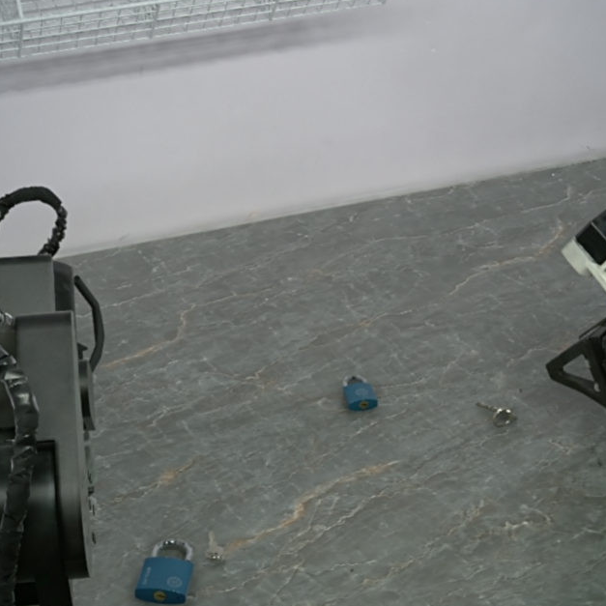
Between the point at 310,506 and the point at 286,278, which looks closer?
the point at 310,506

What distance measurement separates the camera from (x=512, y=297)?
5.232 feet

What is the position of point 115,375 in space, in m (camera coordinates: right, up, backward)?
(-0.163, -0.063, -1.502)

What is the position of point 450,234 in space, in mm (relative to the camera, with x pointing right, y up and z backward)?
(145, 67, -1691)

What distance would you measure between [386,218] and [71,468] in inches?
38.96

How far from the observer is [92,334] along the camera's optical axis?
1555mm

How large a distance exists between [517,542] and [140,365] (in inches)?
15.28

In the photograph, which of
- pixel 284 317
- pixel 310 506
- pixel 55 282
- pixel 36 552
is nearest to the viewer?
pixel 36 552

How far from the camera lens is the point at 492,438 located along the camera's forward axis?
1.417m

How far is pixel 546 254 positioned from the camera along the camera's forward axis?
1657 mm

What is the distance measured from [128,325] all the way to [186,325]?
0.053 metres

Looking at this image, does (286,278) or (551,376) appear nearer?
(551,376)

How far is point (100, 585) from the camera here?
1.279 metres

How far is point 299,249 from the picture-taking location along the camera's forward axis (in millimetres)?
1671

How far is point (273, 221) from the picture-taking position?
1.716m

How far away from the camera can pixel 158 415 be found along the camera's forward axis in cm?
145.2

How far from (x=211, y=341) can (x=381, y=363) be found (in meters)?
0.155
